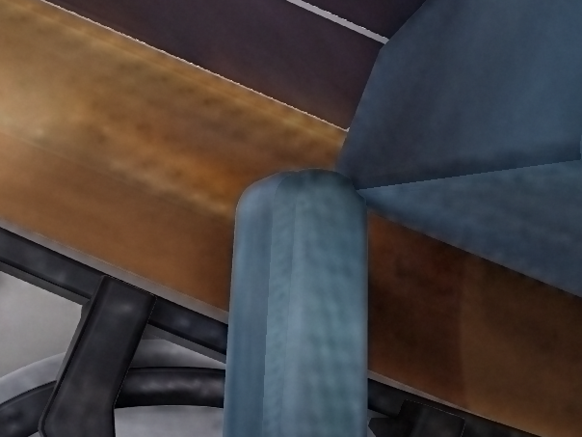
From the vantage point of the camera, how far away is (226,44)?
202 millimetres

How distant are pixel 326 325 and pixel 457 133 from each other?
0.046 m

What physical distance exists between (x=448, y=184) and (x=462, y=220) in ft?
0.090

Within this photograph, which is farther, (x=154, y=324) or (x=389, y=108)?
(x=154, y=324)

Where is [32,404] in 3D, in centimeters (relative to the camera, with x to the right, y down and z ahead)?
(-4.7, 3.4, 17.3)

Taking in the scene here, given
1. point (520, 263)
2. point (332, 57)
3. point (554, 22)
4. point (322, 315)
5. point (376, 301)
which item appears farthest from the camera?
point (376, 301)

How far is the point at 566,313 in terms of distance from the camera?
0.234m

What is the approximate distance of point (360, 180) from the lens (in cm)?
14.9

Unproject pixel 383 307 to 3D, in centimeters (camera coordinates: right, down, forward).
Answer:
(2.1, 2.0, 22.2)

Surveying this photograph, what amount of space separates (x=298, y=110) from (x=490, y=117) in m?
0.126

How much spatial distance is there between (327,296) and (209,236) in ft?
0.235

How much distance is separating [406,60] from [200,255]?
77mm

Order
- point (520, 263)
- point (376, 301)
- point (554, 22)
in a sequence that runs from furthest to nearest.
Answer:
point (376, 301)
point (520, 263)
point (554, 22)

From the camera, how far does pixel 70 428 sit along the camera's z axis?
168mm

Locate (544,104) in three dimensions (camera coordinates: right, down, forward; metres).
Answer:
(0.023, -0.010, 0.087)

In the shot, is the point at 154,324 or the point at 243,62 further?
the point at 243,62

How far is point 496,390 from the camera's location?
0.226 meters

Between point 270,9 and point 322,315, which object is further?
point 270,9

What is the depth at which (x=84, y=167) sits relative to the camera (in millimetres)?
209

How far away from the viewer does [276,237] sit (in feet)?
0.476

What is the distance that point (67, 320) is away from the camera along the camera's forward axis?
191 mm

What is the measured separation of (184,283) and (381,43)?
2.71 inches

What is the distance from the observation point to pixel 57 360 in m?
0.190
